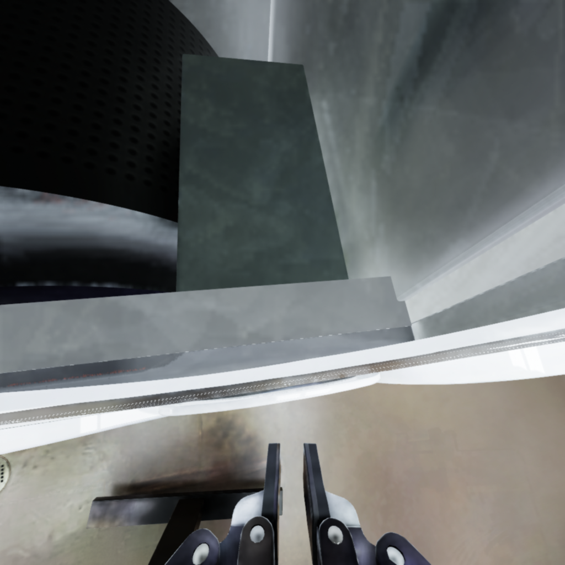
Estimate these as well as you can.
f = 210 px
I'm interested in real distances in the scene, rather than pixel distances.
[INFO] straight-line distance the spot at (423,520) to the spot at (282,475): 594 mm
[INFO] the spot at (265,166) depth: 181 mm
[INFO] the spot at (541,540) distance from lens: 878 mm
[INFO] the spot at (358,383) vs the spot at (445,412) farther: the spot at (445,412)
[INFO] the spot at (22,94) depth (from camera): 183 mm
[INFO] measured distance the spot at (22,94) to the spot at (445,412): 1467 mm
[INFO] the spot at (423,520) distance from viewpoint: 844 mm
